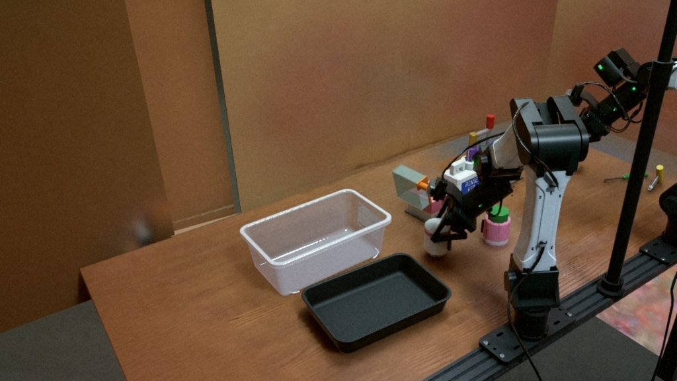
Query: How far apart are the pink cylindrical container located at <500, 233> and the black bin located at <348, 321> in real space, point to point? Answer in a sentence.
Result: I get 1.4 feet.
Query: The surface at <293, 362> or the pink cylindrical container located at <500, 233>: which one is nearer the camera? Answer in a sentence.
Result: The surface at <293, 362> is closer to the camera.
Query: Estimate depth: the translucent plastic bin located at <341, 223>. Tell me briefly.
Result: Looks like 4.6 feet.
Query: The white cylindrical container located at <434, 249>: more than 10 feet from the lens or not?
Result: no
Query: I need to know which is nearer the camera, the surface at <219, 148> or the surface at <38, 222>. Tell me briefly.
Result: Looks like the surface at <38, 222>.
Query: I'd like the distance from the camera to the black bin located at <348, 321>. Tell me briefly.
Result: About 3.7 feet from the camera.
